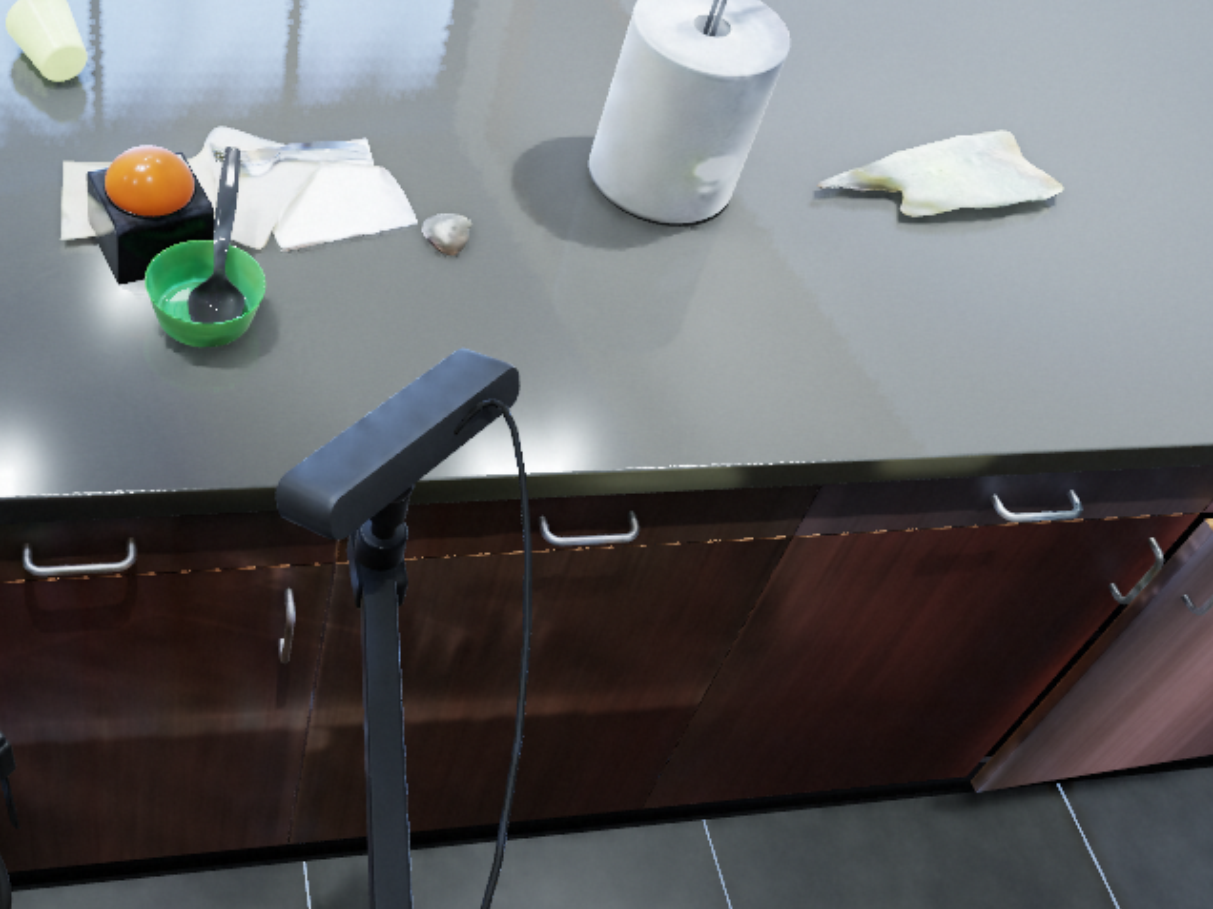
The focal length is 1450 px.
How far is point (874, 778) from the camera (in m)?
2.135
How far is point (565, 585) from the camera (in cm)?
158.7
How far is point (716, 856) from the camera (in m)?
2.141
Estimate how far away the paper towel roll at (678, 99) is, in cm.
159.2
